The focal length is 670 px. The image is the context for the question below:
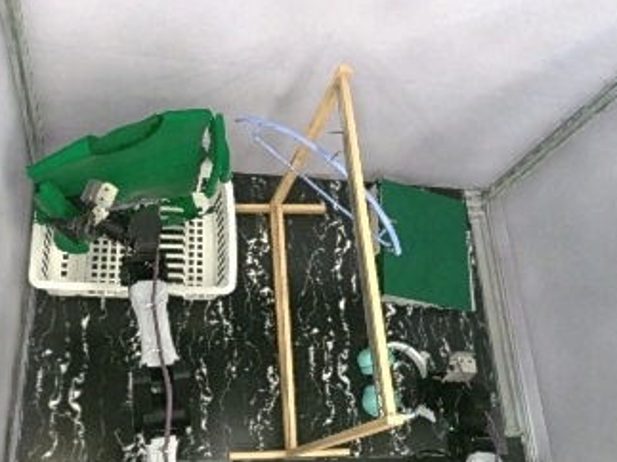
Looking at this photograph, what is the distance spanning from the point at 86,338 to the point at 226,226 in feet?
1.302

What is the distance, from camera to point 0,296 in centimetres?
125.5

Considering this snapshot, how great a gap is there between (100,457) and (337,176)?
92.3 centimetres

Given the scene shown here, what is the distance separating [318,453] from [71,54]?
97.9 cm

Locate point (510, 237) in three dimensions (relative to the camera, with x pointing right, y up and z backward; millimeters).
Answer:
(558, -18, -1882)

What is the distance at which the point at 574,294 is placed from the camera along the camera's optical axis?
5.308ft

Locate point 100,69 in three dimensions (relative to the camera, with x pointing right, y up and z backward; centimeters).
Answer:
(-41.2, 31.9, -130.4)

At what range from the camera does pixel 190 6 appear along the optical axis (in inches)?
45.76

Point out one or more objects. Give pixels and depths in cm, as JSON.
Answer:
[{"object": "white plastic basket", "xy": [211, 237], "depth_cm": 162.1}, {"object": "wooden rack", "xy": [358, 193], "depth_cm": 109.3}]

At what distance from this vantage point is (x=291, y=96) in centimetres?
145.1

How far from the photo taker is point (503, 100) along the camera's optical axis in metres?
1.540

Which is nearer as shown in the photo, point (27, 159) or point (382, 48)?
point (382, 48)

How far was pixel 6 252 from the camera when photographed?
128.8 cm

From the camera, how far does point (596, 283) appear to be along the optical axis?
1544mm

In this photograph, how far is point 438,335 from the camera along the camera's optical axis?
1.700 metres

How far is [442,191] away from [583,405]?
64.6 centimetres
